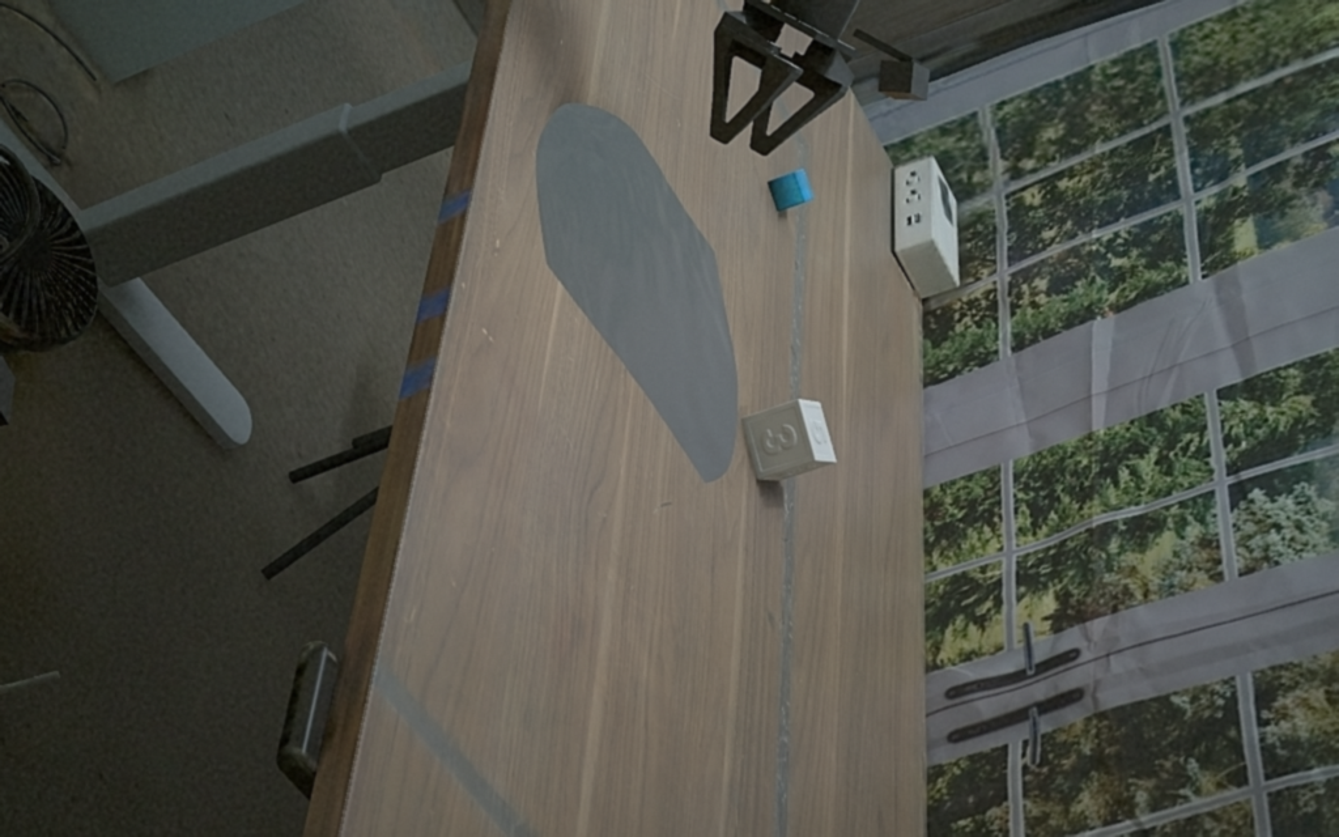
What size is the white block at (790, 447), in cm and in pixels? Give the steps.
True span ≈ 6.0 cm
Endpoints: (777, 405), (799, 474)
Span in pixels = √((799 - 777)² + (474 - 405)²) = 72 px
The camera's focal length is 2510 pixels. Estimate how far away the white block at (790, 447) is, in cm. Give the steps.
Depth = focal length × true span / span in pixels = 2510 × 6.0 / 72 = 209.2 cm
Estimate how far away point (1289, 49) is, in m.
2.540
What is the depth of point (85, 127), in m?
2.883
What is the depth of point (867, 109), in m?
2.875
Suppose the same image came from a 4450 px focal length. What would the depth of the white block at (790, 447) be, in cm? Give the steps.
Depth = focal length × true span / span in pixels = 4450 × 6.0 / 72 = 370.8 cm
